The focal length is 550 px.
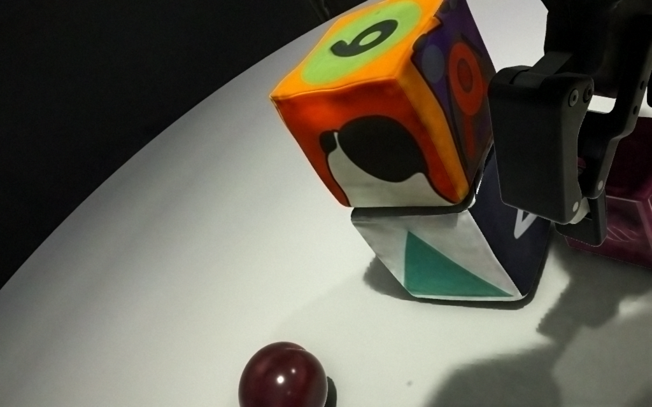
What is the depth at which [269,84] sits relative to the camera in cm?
80.3

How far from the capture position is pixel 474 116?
0.263 m

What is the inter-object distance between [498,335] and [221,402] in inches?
7.51

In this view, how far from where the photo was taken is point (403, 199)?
0.884 ft

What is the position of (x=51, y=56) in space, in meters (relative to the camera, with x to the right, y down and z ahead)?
(-0.462, -0.248, 0.922)

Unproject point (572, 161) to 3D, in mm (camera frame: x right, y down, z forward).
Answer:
(85, -15, 188)

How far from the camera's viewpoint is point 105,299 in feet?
1.885

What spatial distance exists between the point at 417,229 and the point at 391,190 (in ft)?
0.100

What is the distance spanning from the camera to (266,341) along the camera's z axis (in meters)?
0.390

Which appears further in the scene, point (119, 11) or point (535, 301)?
point (119, 11)

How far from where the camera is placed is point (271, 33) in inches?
42.68

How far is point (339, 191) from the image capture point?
0.290 meters

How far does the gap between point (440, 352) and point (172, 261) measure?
0.334 metres

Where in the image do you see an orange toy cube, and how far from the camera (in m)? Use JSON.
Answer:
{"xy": [394, 141], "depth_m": 0.242}

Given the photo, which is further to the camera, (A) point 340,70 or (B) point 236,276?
(B) point 236,276

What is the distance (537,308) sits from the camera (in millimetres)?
292

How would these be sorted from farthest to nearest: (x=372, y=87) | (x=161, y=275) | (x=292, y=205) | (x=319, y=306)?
(x=161, y=275) > (x=292, y=205) > (x=319, y=306) > (x=372, y=87)
